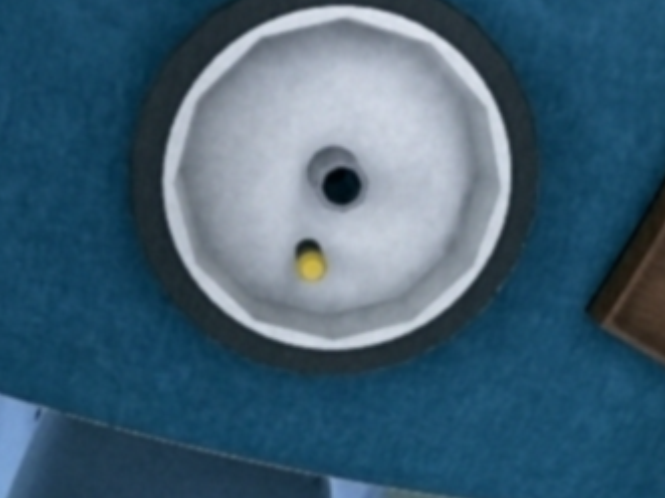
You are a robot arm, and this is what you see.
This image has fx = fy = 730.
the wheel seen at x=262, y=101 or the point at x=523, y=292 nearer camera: the wheel seen at x=262, y=101
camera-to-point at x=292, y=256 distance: 0.268 m
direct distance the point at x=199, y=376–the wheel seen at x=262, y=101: 0.111 m
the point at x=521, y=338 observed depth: 0.295 m
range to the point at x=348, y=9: 0.220 m
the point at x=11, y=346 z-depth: 0.272 m
